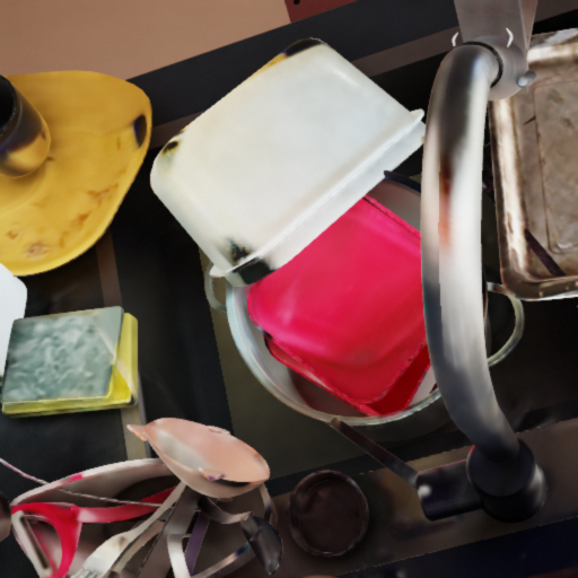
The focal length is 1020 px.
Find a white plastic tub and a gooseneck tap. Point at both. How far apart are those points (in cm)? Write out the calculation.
White plastic tub: pixel (342, 125), depth ≈ 85.7 cm
Gooseneck tap: pixel (454, 148), depth ≈ 44.4 cm
Gap across the image ≈ 8.1 cm
Depth gap = 85.7 - 44.4 = 41.3 cm
Distance = sqrt(gap across the image^2 + depth gap^2) = sqrt(8.1^2 + 41.3^2) = 42.1 cm
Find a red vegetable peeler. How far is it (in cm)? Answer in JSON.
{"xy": [60, 516], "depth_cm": 77.4}
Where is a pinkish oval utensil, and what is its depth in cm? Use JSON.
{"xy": [233, 463], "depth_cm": 71.8}
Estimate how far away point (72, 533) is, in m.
0.766
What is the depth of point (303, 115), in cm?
85.2
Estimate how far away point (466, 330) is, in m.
0.450
